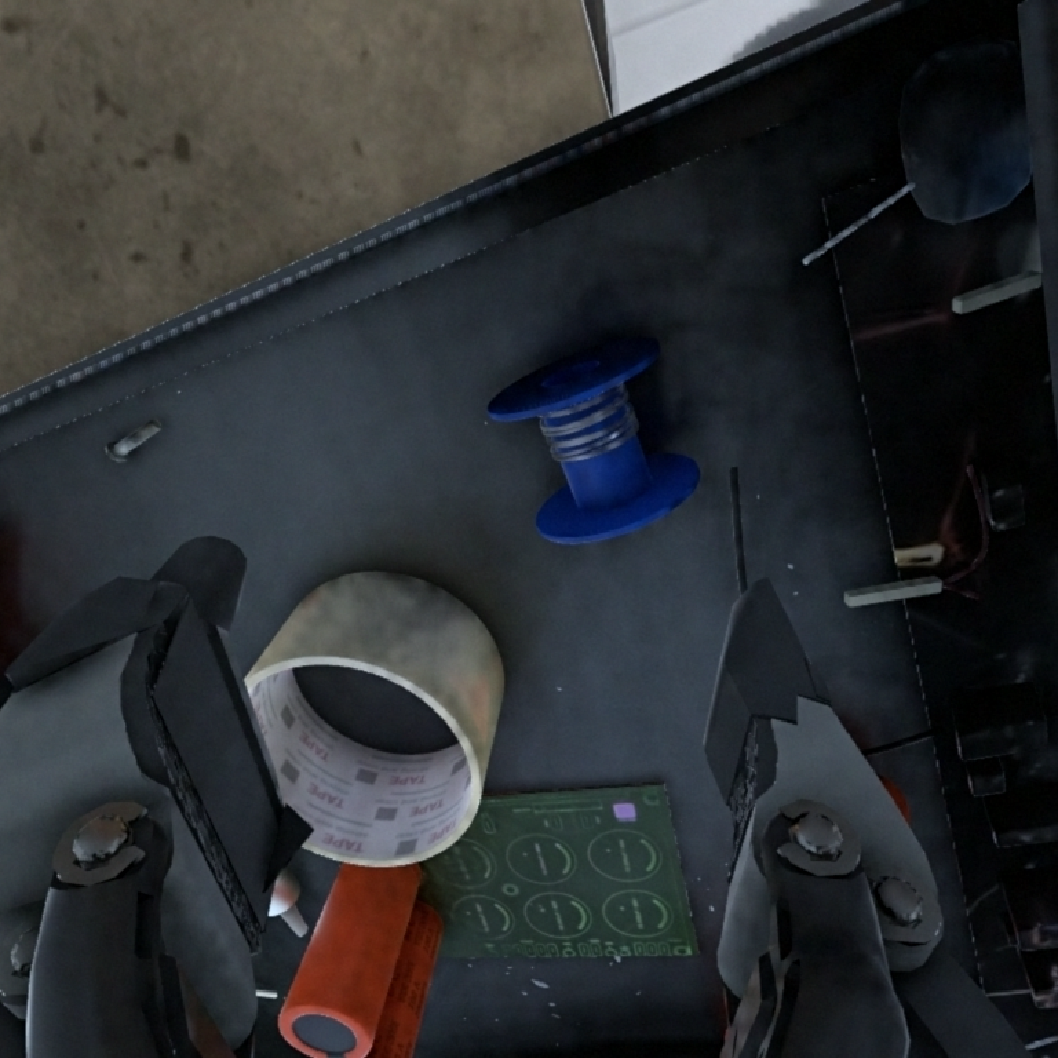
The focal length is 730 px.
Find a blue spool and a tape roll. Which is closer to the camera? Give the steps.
Blue spool: pixel (590, 383), depth ~ 17.6 cm
Tape roll: pixel (349, 814), depth ~ 26.9 cm
Compare the depths: 17.6 < 26.9
Closer: blue spool
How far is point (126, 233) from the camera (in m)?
0.224
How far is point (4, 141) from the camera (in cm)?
21.7
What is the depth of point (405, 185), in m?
0.206
